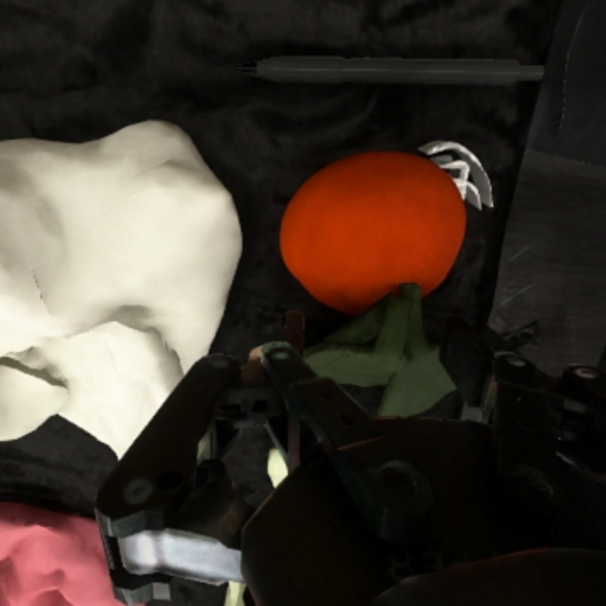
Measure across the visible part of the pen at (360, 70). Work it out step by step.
Actual span ≈ 14.3 cm
Edges: (236, 69), (543, 72)
Apparent span = √((543 - 236)² + (72 - 69)²) = 307 px
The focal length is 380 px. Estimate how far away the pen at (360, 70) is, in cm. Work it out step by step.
Depth = focal length × actual span / apparent span = 380 × 14.3 / 307 = 17.7 cm
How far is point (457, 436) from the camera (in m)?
0.092
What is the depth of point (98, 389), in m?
0.245
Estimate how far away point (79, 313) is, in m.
0.162
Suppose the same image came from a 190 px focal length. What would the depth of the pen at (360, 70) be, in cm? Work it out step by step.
Depth = focal length × actual span / apparent span = 190 × 14.3 / 307 = 8.9 cm
